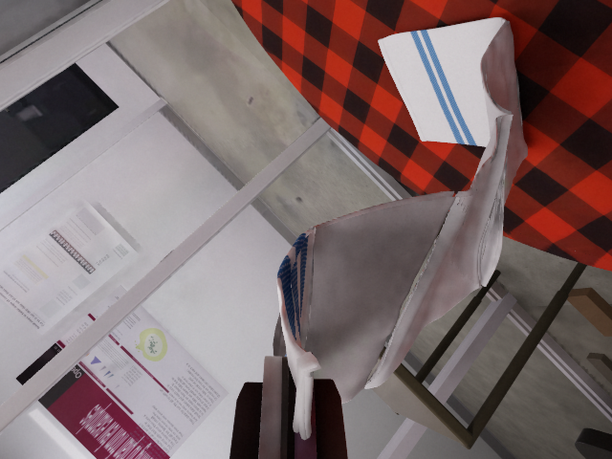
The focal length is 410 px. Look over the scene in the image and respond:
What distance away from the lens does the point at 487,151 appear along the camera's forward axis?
247mm

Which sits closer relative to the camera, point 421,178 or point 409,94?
point 409,94

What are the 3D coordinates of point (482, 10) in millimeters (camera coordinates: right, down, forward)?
(153, -190, 363)

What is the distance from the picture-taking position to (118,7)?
1.639 metres

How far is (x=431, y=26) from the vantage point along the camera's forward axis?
407 mm

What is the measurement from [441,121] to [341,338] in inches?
13.92

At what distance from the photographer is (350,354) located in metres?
0.226

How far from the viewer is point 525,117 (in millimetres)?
407

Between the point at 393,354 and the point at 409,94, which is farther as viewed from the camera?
the point at 409,94

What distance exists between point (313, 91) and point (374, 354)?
47.3 centimetres

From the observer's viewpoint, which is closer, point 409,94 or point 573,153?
point 573,153

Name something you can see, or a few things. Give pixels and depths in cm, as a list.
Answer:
- white cloth [325,310]: 19.0 cm

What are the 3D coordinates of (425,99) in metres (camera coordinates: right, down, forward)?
(0.137, -0.149, 0.476)

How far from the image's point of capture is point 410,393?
4.099 ft

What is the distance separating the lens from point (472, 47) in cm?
38.5

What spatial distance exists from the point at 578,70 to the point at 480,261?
0.180m

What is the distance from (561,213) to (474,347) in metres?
1.613

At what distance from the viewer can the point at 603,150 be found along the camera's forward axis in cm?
37.8
